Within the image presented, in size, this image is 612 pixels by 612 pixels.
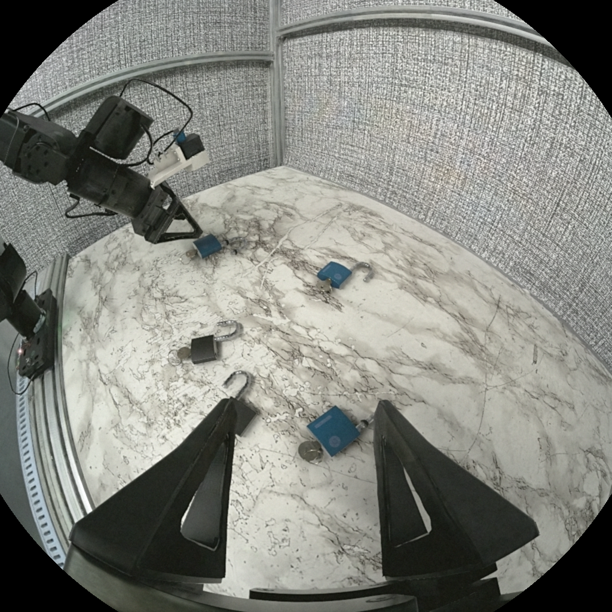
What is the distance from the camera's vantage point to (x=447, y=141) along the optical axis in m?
0.366

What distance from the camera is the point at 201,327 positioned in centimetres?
29.3

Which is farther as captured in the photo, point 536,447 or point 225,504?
point 536,447

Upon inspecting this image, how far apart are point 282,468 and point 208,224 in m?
0.454

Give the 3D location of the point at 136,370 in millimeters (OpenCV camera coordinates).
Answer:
(-207, 79, 246)

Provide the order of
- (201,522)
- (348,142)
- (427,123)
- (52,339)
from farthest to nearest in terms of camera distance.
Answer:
(348,142)
(427,123)
(52,339)
(201,522)

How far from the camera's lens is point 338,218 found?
473mm

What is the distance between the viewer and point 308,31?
1.200 feet

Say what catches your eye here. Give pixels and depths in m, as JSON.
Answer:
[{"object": "grey key", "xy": [312, 453], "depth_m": 0.191}, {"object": "blue padlock", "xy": [336, 278], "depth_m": 0.331}]

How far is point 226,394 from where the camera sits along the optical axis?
0.776ft

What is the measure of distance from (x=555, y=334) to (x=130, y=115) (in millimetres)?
686

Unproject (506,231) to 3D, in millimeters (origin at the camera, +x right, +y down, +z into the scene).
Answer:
(404, -150, 367)

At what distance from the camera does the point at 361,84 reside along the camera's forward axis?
412 millimetres

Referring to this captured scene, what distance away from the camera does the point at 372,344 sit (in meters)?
0.279

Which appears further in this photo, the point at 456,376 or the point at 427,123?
the point at 427,123

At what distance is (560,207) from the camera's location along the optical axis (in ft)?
0.815

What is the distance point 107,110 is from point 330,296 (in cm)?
36.7

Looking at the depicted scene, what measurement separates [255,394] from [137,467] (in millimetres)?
155
